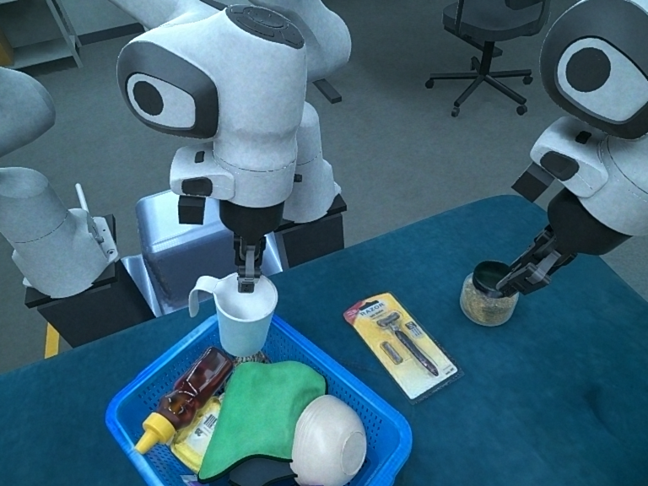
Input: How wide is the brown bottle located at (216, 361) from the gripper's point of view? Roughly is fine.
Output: 0.05 m
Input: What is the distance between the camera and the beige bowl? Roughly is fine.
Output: 0.53 m
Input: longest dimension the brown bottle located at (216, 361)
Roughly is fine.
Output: 0.12 m
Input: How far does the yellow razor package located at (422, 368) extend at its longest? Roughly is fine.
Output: 0.20 m
